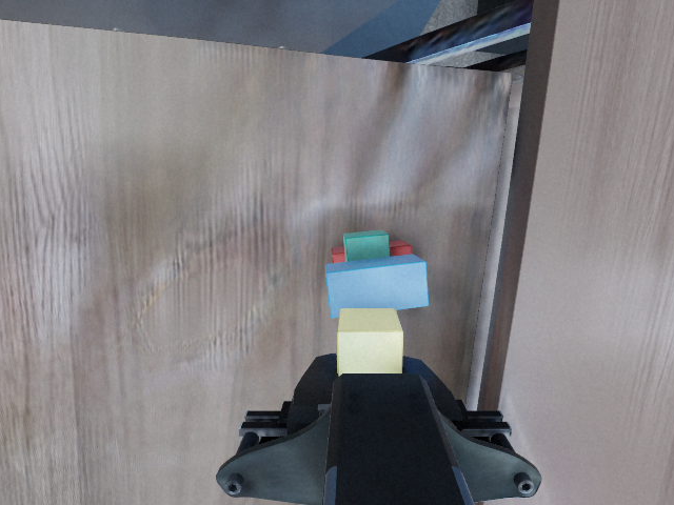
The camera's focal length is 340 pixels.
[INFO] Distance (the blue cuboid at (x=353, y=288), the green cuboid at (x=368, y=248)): 0.036 metres
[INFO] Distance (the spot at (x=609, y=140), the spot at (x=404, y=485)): 0.170 metres
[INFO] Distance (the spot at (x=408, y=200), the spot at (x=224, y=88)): 0.165 metres
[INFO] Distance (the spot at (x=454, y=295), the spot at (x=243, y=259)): 0.183 metres
